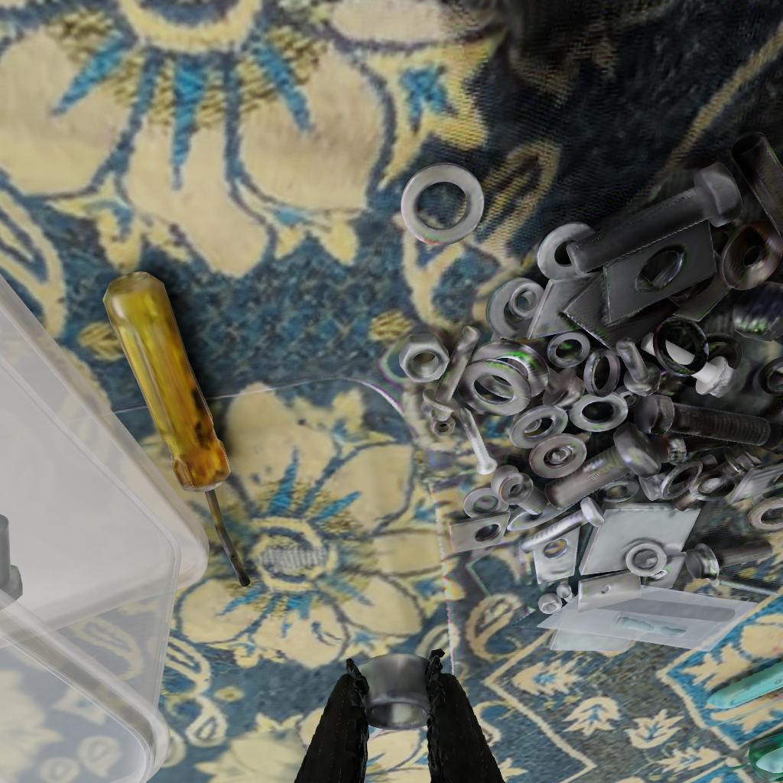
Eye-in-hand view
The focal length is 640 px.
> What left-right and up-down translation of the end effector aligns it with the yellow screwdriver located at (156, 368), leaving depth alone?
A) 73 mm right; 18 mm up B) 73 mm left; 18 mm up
B
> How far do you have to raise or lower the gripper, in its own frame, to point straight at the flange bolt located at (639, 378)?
5 mm up.
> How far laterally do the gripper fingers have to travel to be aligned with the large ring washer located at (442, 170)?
13 mm right.
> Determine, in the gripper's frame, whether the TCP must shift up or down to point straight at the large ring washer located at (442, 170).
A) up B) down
A
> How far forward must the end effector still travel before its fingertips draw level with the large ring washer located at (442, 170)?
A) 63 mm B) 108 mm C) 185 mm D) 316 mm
B
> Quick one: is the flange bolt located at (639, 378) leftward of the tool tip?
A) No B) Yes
A
